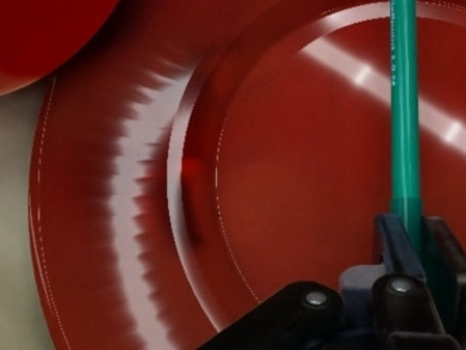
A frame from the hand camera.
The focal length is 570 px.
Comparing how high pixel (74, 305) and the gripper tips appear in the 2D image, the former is lower.
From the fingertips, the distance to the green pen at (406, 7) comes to 7.3cm.
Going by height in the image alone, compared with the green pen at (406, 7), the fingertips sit lower.
